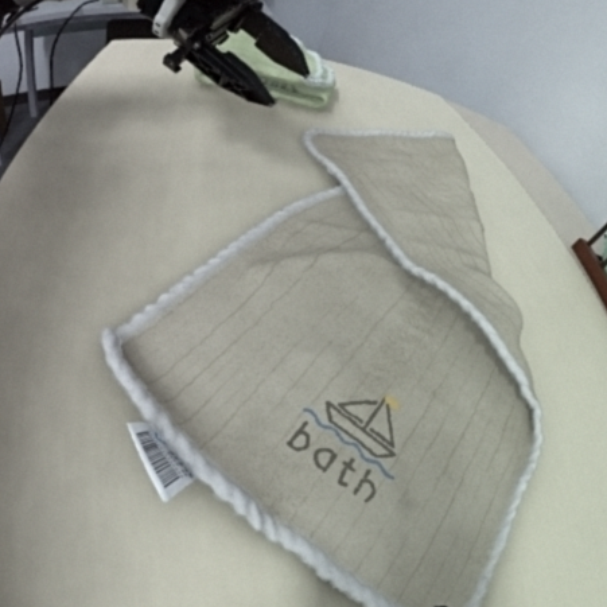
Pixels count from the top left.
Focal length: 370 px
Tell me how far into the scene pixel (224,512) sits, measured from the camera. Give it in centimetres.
Approx. 13.4 centimetres

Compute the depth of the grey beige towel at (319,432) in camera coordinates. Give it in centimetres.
Approx. 16.2 centimetres

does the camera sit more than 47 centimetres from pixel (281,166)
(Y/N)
N

